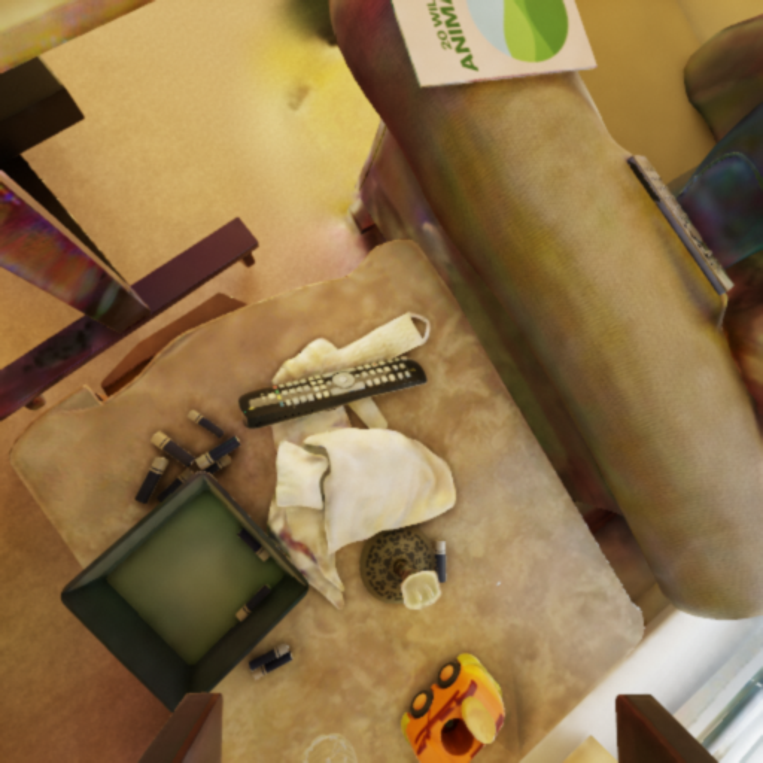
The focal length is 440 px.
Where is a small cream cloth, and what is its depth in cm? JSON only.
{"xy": [392, 343], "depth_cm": 56.4}
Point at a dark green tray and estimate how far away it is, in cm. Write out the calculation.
Position in the image: (185, 635)
Edges: (129, 530), (245, 656)
Size in pixels = sqrt((245 - 129)^2 + (656 - 530)^2) = 171 px
True size ≈ 17.3 cm
Depth = focal length * true size / size in pixels = 440 * 17.3 / 171 = 44.5 cm
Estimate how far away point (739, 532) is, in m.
0.505
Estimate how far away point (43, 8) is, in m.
0.311
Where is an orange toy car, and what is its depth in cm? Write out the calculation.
Position in the image: (470, 687)
Edges: (415, 755), (493, 678)
Size in pixels = sqrt((493 - 415)^2 + (755 - 678)^2) = 110 px
True size ≈ 12.2 cm
Depth = focal length * true size / size in pixels = 440 * 12.2 / 110 = 48.8 cm
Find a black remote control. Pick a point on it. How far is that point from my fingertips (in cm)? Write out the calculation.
Where the fingertips would meet: at (415, 709), depth ≈ 10.0 cm
Black remote control: at (401, 377), depth ≈ 52.6 cm
Forward = object depth - fingertip depth = 52.6 - 10.0 = 42.6 cm
Right of the fingertips ≈ 1.6 cm
Down from the fingertips ≈ -7.8 cm
Distance = sqrt(forward^2 + right^2 + down^2) = sqrt(42.6^2 + 1.6^2 + (-7.8)^2) = 43.3 cm
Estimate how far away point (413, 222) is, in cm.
96.0
